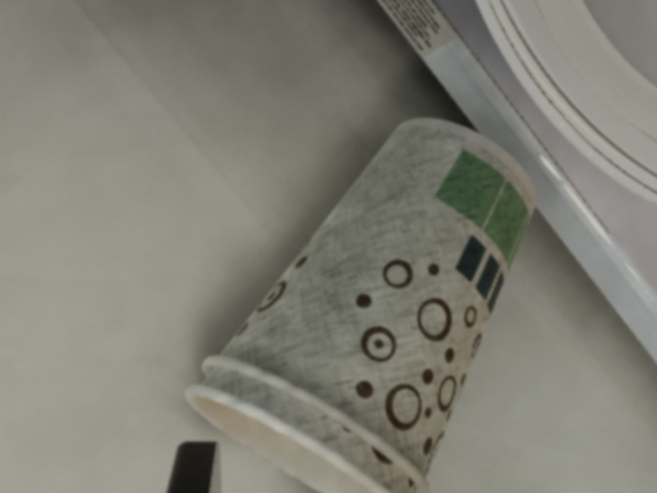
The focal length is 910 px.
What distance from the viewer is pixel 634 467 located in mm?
399

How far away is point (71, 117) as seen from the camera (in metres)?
0.329

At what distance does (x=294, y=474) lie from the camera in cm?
34.5

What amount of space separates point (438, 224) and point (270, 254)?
7.7 centimetres

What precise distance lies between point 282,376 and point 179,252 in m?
0.084

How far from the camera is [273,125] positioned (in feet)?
1.162

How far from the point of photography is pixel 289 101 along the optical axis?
1.171 feet

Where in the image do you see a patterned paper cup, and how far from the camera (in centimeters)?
(385, 279), 29.1 centimeters

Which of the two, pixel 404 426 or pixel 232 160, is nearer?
pixel 404 426

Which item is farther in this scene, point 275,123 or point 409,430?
point 275,123

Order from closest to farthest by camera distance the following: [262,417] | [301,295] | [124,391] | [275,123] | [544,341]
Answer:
[262,417], [301,295], [124,391], [275,123], [544,341]

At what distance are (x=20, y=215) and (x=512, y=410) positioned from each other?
0.693ft

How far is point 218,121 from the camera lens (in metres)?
0.347

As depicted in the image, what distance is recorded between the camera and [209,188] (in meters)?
0.344

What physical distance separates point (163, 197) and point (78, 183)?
0.031 meters

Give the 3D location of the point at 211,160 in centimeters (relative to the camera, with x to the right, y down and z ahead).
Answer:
(-4.4, -3.3, 34.5)

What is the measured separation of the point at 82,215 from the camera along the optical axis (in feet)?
1.076

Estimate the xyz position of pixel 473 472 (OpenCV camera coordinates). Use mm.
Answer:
(59, 92, 374)
